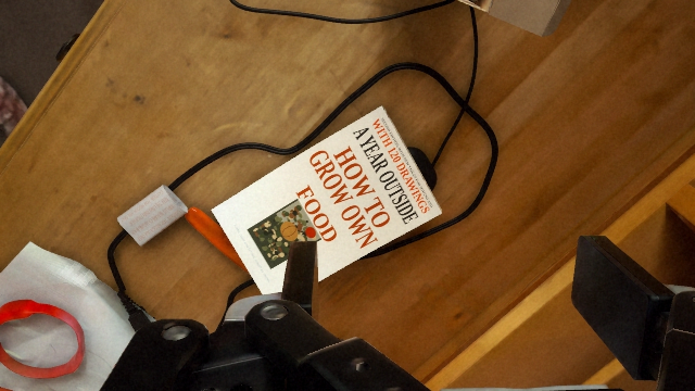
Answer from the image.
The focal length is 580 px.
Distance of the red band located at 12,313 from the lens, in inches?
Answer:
21.6 inches from the camera.
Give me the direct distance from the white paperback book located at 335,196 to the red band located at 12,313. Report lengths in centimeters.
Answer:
My estimate is 32.5 centimeters.
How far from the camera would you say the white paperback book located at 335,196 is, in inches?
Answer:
That's 20.0 inches.
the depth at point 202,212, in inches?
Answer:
Roughly 20.9 inches from the viewpoint.
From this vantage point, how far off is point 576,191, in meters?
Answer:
Looks like 0.564 meters.
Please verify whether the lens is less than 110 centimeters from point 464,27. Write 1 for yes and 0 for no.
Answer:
1
